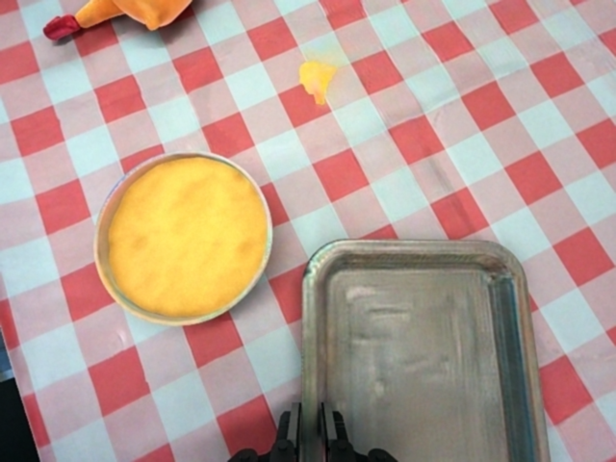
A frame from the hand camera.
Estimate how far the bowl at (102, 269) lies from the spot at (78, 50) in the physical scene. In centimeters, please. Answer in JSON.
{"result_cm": 24.2}

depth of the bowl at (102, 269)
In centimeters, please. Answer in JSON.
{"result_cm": 14.7}

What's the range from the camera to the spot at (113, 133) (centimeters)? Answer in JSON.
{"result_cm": 21.7}

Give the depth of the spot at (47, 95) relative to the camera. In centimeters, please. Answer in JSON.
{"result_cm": 22.1}

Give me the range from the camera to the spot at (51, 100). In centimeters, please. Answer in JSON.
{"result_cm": 22.1}

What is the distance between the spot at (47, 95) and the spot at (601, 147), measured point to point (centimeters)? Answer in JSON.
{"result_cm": 53.2}

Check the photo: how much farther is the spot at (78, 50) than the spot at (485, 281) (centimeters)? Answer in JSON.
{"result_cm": 3.4}

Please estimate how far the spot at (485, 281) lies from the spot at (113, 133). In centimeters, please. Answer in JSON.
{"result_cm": 36.3}

